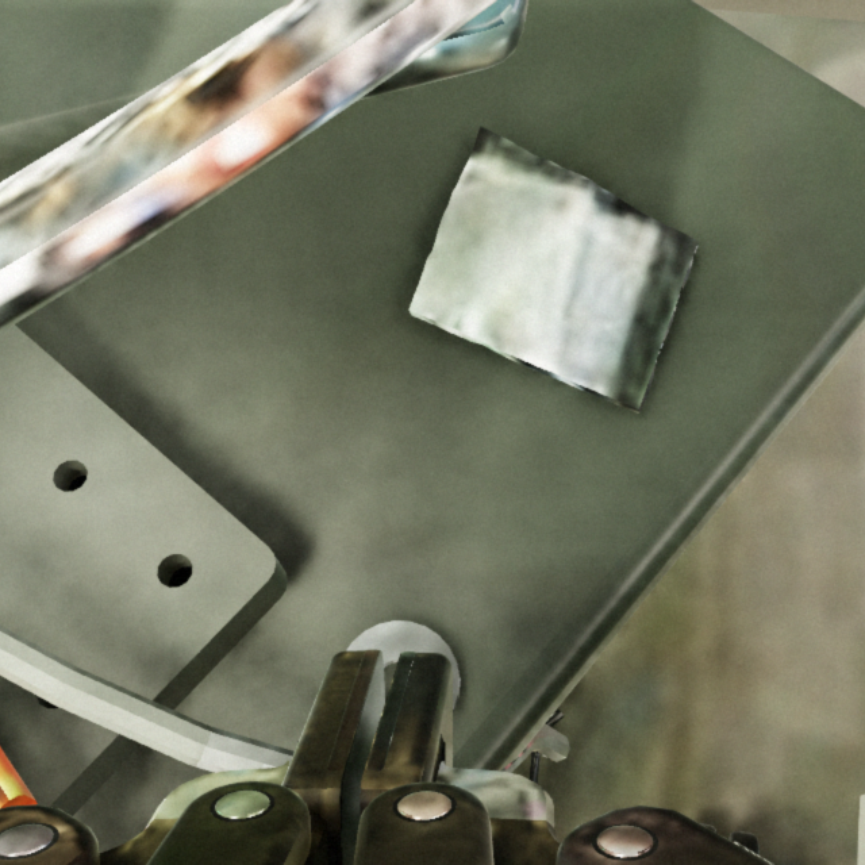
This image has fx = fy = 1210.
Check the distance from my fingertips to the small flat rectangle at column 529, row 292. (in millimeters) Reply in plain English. The straight-line distance between the gripper tips and the small flat rectangle is 94mm.
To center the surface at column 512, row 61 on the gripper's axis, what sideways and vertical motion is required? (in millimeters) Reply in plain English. Aligning the claw with the surface at column 512, row 61 in gripper coordinates takes 13mm right and 92mm up.
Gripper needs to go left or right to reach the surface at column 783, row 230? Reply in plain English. With the gripper as reference, the surface at column 783, row 230 sits to the right.
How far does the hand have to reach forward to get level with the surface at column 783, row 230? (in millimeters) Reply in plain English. The surface at column 783, row 230 lies ahead of the gripper tips, along the gripper axis, by 92mm.
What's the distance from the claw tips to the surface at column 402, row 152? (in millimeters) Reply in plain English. Distance from the fingertips to the surface at column 402, row 152: 127mm.
